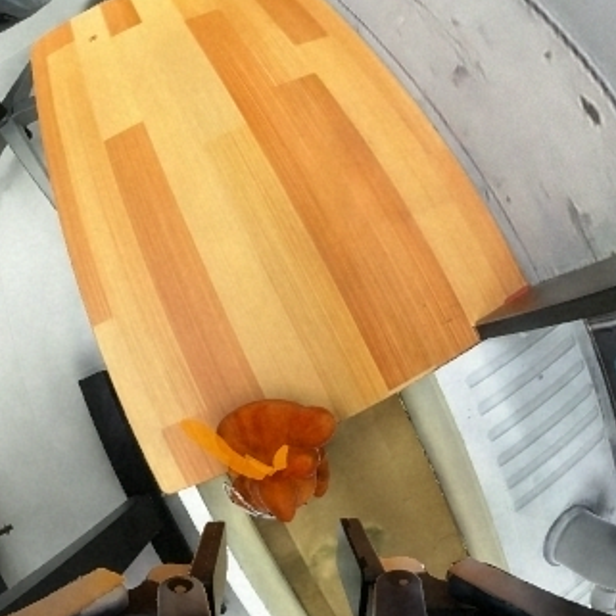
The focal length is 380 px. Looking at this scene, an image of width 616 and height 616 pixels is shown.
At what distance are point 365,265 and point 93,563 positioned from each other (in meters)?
0.537

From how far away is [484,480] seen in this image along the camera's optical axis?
0.642 ft

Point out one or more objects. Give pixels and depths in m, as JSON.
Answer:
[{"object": "orange stuffed toy", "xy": [290, 473], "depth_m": 0.167}, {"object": "gray faucet", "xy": [588, 559], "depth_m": 0.150}]

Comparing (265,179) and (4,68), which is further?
(4,68)

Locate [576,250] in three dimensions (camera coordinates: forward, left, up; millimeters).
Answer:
(162, -139, 26)

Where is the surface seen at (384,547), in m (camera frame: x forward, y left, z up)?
(0.279, -0.070, -0.204)

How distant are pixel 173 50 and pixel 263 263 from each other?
183 mm

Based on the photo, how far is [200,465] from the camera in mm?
189

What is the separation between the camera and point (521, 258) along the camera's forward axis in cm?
20.9

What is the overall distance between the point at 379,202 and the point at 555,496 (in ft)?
0.734

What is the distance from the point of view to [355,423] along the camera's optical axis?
29.2cm

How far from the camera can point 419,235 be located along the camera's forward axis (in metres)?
0.213

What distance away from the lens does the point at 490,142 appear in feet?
0.606

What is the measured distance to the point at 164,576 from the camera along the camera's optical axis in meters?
0.082

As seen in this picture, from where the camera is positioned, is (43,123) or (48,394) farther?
(48,394)

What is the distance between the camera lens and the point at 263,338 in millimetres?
201

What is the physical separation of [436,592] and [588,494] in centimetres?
21.0

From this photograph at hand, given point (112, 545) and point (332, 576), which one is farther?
point (112, 545)
